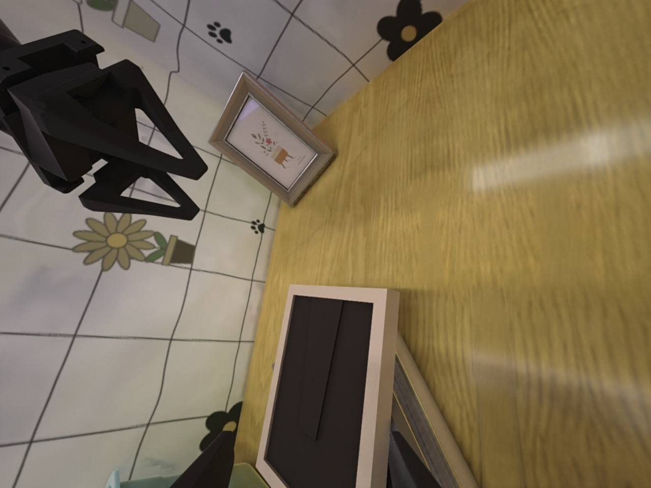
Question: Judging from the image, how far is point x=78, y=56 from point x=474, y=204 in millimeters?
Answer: 315

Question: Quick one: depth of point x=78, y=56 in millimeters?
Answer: 146

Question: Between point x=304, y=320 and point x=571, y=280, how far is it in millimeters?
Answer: 224

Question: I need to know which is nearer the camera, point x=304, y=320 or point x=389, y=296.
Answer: point x=389, y=296

